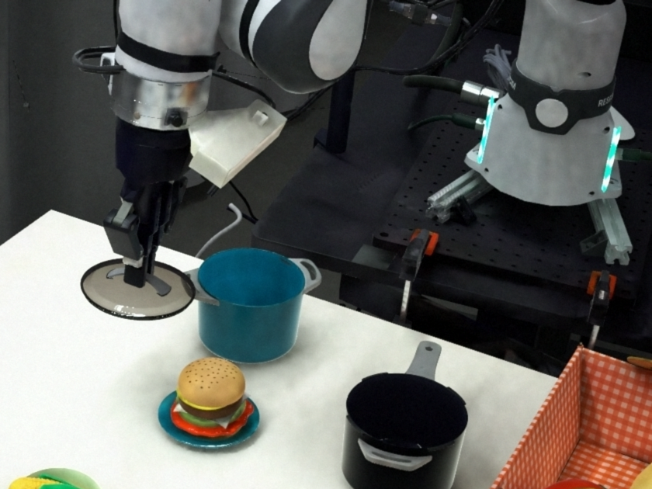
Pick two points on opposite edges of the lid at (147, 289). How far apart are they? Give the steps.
Real size ~ 11.3 cm
Opposite edges: (80, 284), (195, 294)
Apparent size = sqrt((195 - 80)**2 + (294 - 284)**2) = 115 px
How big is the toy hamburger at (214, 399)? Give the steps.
Real size ~ 7.9 cm
Opposite edges: (205, 439), (224, 359)
Apparent size = sqrt((224 - 205)**2 + (439 - 359)**2) = 82 px
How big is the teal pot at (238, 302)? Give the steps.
Real size ~ 12.3 cm
Opposite edges: (198, 317), (311, 290)
Apparent size = sqrt((311 - 198)**2 + (317 - 290)**2) = 116 px
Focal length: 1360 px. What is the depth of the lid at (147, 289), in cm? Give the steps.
Depth = focal length * real size / apparent size = 1360 * 11.3 / 115 = 133.6 cm
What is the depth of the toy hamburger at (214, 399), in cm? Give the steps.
Depth = focal length * real size / apparent size = 1360 * 7.9 / 82 = 131.0 cm
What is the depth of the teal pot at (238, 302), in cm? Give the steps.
Depth = focal length * real size / apparent size = 1360 * 12.3 / 116 = 144.2 cm
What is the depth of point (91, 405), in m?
1.362
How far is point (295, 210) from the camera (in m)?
1.642
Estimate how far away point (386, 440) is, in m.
1.342
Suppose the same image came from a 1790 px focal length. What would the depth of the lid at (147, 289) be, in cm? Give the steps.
Depth = focal length * real size / apparent size = 1790 * 11.3 / 115 = 175.9 cm
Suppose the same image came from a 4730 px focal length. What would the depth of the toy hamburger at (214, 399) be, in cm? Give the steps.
Depth = focal length * real size / apparent size = 4730 * 7.9 / 82 = 455.7 cm
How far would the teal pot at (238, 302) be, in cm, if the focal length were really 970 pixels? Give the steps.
Depth = focal length * real size / apparent size = 970 * 12.3 / 116 = 102.9 cm
